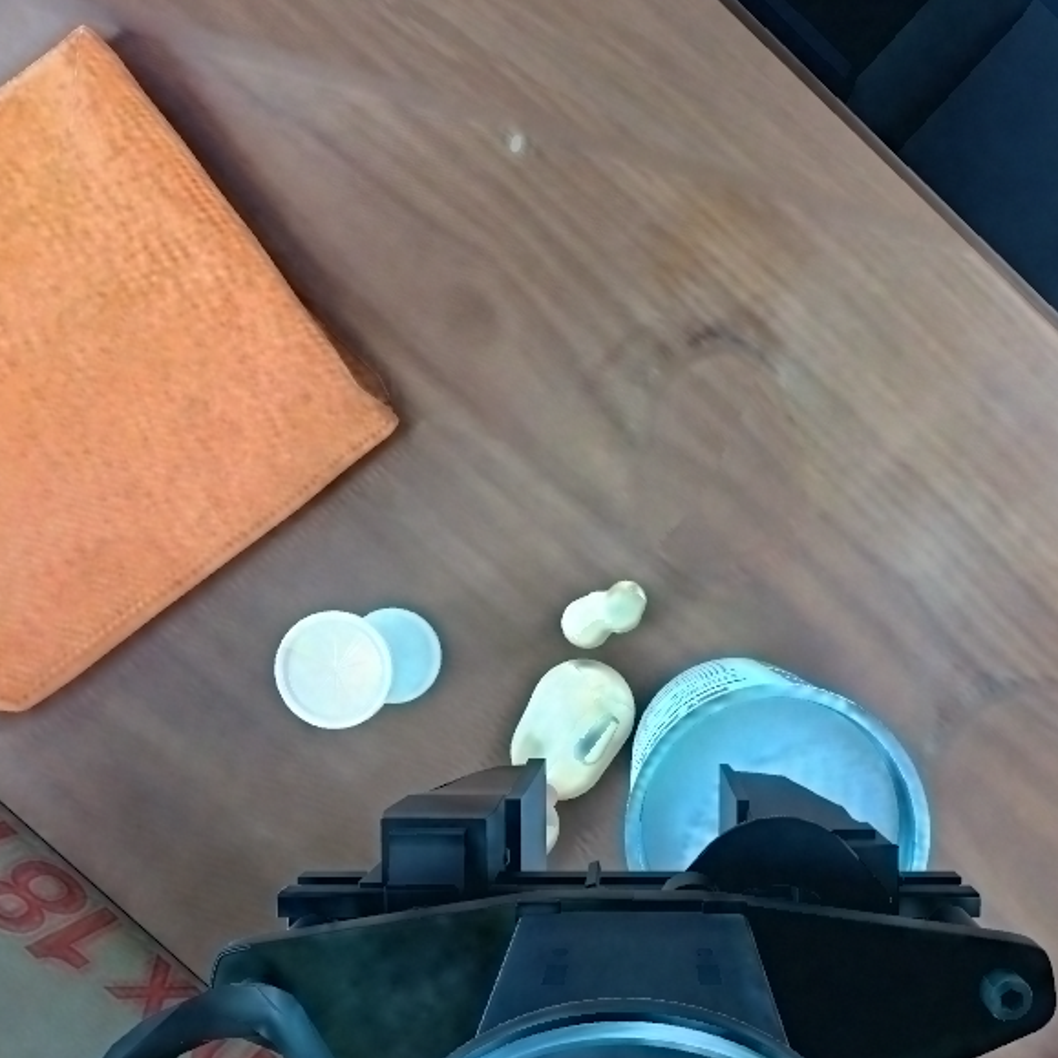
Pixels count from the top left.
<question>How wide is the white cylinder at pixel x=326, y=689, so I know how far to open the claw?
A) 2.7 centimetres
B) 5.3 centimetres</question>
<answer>A</answer>
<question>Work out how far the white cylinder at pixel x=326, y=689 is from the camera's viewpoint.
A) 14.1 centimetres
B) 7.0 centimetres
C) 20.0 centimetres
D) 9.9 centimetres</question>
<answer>C</answer>
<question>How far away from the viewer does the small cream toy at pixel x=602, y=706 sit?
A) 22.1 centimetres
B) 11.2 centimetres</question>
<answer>A</answer>
